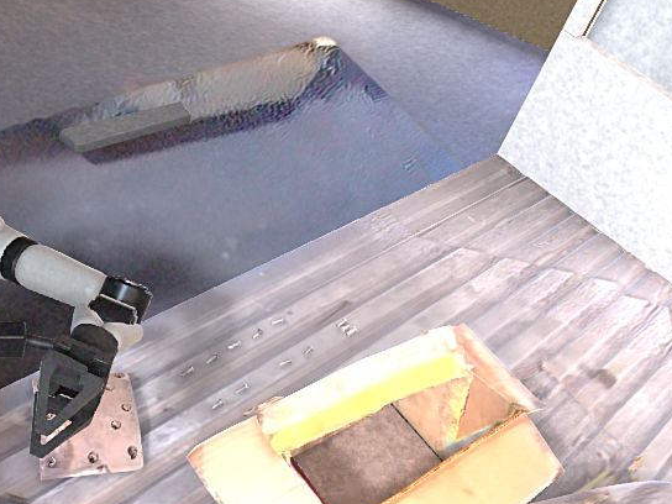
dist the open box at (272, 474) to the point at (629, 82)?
The open box at (272, 474) and the point at (629, 82) are 138 centimeters apart.
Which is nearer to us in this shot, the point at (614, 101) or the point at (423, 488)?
Between the point at (614, 101) and the point at (423, 488), the one that comes first in depth is the point at (423, 488).
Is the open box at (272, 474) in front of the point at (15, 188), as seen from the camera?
yes
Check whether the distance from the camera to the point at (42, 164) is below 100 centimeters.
no
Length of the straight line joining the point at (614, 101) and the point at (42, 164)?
A string stretched from the point at (614, 101) to the point at (42, 164) would measure 175 centimeters.
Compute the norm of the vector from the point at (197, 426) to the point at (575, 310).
From the point at (197, 426) to the point at (575, 310) it is 94 centimeters.
